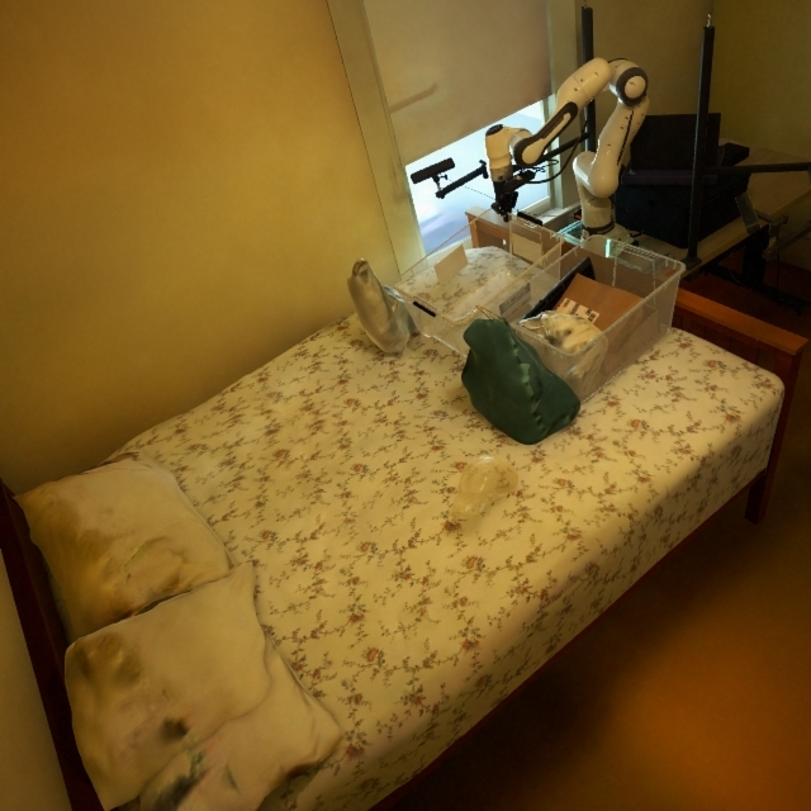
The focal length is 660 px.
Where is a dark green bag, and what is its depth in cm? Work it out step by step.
Position in the image: (526, 401)
Edges: (462, 335), (557, 430)
Size in the image = sqrt((557 - 462)^2 + (430 - 335)^2) = 134 px
Physical size: about 41.7 cm
Depth = focal length * physical size / size in the image = 660 * 41.7 / 134 = 205.4 cm
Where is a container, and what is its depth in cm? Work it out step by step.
Position in the image: (627, 338)
Edges: (560, 257), (640, 355)
Size in the image = sqrt((640 - 560)^2 + (355 - 257)^2) = 127 px
Physical size: about 44.2 cm
Depth = focal length * physical size / size in the image = 660 * 44.2 / 127 = 229.7 cm
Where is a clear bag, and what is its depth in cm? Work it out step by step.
Position in the image: (493, 477)
Edges: (453, 503), (509, 463)
Size in the image = sqrt((509 - 453)^2 + (503 - 463)^2) = 69 px
Physical size: about 20.0 cm
Depth = focal length * physical size / size in the image = 660 * 20.0 / 69 = 191.3 cm
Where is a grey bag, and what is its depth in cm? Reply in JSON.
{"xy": [383, 313], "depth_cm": 242.9}
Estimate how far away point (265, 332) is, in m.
2.861
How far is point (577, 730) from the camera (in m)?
2.173
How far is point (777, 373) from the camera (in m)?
2.061
